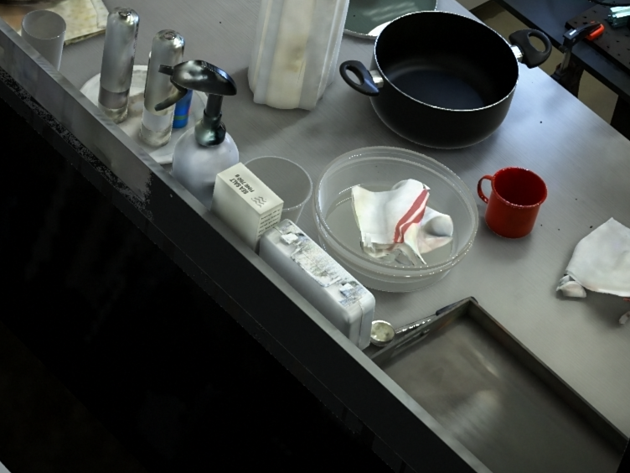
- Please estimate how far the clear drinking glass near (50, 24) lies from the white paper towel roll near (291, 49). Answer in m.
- ~0.39 m.
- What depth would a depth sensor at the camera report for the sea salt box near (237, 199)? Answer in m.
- ~3.43 m.
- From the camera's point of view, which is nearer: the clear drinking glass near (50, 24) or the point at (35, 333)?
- The clear drinking glass near (50, 24).
